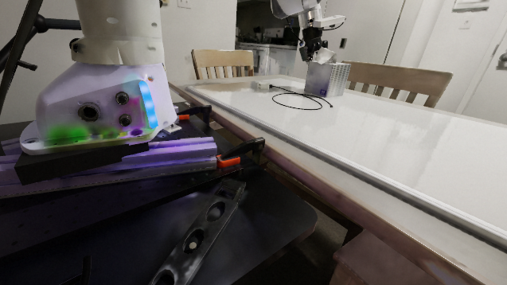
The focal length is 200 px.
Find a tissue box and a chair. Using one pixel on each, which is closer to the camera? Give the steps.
Tissue box: at (323, 74), depth: about 77.8 cm
Chair: at (402, 77), depth: about 88.4 cm
Compare the depths: 77.8 < 88.4
Closer: tissue box
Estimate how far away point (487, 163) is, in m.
0.381
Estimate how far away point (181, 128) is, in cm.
48.3
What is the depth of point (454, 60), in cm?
185.8
